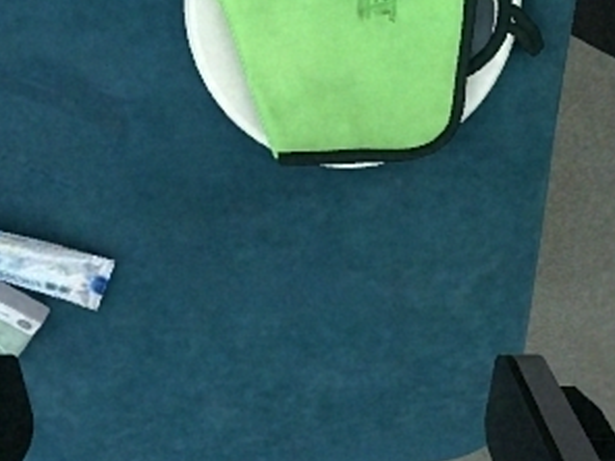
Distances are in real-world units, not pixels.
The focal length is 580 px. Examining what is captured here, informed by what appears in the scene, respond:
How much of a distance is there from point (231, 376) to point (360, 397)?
0.388 ft

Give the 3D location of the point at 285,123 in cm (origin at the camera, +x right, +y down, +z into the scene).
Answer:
(-1.4, -7.1, 37.4)

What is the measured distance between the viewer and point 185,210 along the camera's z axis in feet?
1.437

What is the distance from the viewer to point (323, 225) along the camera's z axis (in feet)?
1.457

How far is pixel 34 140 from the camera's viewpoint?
0.408 metres

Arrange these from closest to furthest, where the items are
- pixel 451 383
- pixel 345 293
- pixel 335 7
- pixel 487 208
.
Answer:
pixel 335 7 → pixel 487 208 → pixel 345 293 → pixel 451 383

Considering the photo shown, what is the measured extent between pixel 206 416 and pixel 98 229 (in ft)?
0.699

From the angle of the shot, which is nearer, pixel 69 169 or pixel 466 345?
pixel 69 169

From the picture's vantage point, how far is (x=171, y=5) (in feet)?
1.177

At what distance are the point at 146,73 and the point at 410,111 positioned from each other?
0.179 meters

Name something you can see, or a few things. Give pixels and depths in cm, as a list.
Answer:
- white plate [217, 48]: 35.8 cm

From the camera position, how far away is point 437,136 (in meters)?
0.374

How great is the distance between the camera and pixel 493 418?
10.8 centimetres

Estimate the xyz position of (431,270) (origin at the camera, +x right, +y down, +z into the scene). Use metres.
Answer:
(0.099, 0.031, 0.466)

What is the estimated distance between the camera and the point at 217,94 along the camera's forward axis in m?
0.369

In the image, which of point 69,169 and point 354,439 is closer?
point 69,169

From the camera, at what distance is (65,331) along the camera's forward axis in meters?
0.500

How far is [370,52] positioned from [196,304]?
25.2 cm
